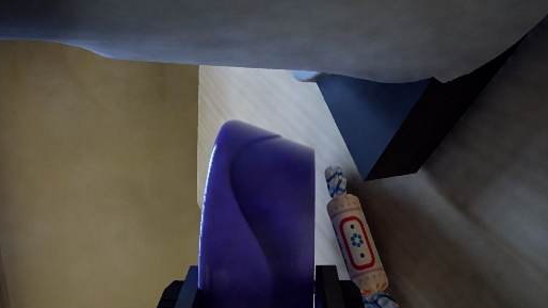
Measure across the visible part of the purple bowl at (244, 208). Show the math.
True span: about 3.7 cm
Opposite edges: (200, 234), (314, 235)
Span in the image = sqrt((314 - 200)^2 + (235 - 234)^2) = 114 px
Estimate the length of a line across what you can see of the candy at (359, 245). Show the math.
True span: about 1.4 cm
Opposite edges: (341, 252), (373, 240)
Span in the image = sqrt((373 - 341)^2 + (252 - 240)^2) = 34 px
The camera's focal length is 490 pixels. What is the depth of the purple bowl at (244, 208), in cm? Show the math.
Distance = focal length * true span / span in the image = 490 * 3.7 / 114 = 15.9 cm
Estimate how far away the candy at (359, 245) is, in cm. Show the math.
Distance = focal length * true span / span in the image = 490 * 1.4 / 34 = 20.2 cm
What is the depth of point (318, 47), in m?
0.110
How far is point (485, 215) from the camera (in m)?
0.144
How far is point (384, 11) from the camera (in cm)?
9.6
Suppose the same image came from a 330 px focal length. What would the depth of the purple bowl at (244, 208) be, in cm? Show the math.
Distance = focal length * true span / span in the image = 330 * 3.7 / 114 = 10.7 cm
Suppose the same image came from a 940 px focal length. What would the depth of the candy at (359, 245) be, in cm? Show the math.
Distance = focal length * true span / span in the image = 940 * 1.4 / 34 = 38.7 cm
